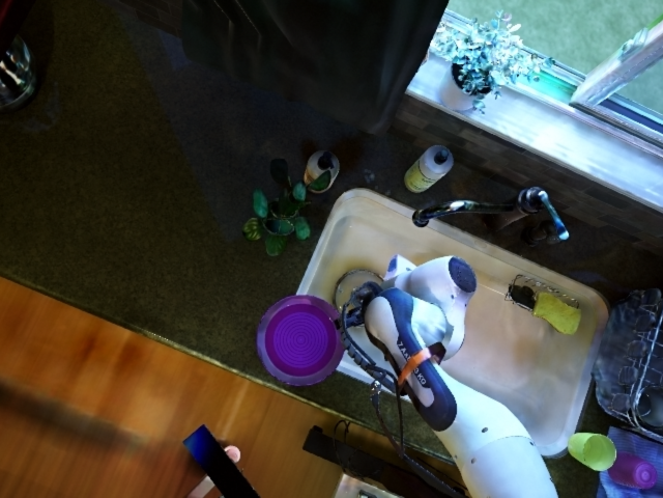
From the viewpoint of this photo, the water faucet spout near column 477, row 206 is 4ft away.
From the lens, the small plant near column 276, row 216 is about 4ft away.
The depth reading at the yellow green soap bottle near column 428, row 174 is 4ft.
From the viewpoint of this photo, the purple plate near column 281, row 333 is 4ft away.
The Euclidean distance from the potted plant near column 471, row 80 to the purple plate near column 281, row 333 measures 2ft.
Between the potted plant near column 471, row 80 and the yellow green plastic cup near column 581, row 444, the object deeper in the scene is the yellow green plastic cup.
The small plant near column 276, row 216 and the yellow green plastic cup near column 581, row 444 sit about 3ft from each other.
